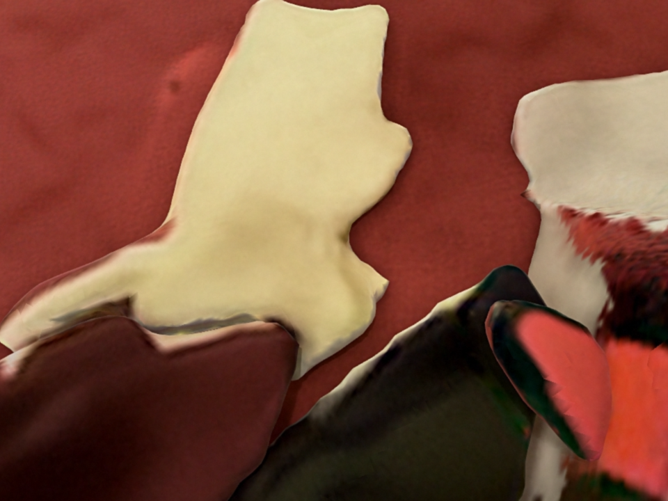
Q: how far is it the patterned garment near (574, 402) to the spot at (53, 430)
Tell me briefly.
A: Somewhere around 0.243 m.
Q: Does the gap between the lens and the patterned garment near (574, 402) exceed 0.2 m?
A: yes
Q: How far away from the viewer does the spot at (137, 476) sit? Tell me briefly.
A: About 0.305 m from the camera.
